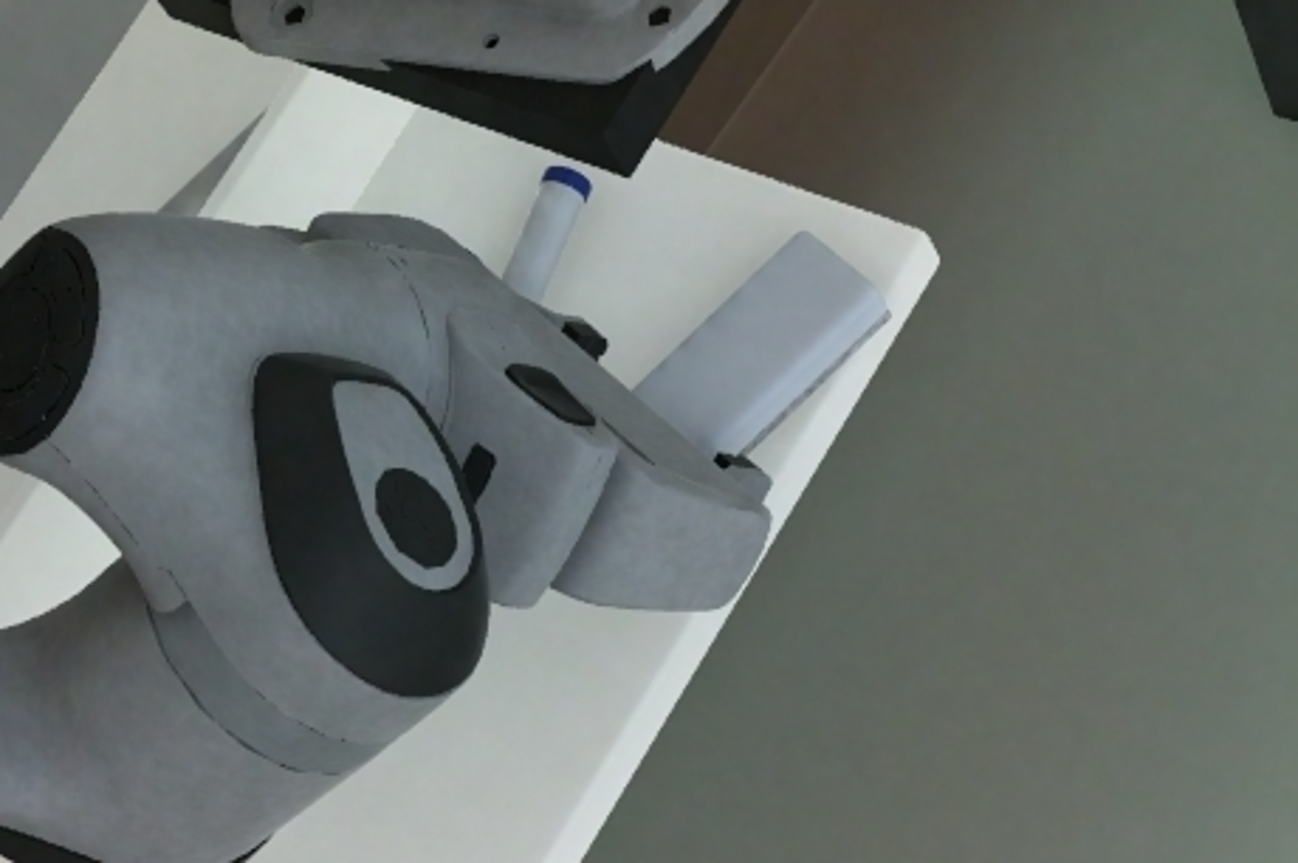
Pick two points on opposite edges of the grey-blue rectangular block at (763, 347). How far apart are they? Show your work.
True size ~ 4.6 cm
Opposite edges: (722, 304), (809, 395)
Size in the image = sqrt((809 - 722)**2 + (395 - 304)**2) = 126 px
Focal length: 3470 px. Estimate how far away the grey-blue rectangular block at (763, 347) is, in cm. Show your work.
Distance from the camera = focal length * true size / size in the image = 3470 * 4.6 / 126 = 126.7 cm
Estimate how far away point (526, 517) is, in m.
1.08
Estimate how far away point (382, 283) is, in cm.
108.2
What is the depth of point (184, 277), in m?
1.02
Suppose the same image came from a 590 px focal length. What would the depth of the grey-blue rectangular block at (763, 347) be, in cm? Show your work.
Distance from the camera = focal length * true size / size in the image = 590 * 4.6 / 126 = 21.5 cm
